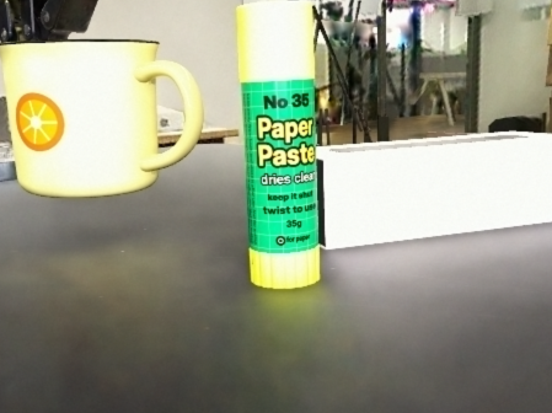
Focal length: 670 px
To pick up the green glue stick seen at x=284, y=216, how wide is it across, in cm? No need to be exact.
Approx. 3cm

Need to know the nearer one: the yellow mug or the green glue stick seen at x=284, y=216.
The green glue stick

Estimate the actual length of the green glue stick seen at x=284, y=216. Give it in cm. No need to be exact.
Approx. 8cm

Can you estimate how wide the yellow mug actually is, in cm? No need to be exact.
Approx. 11cm

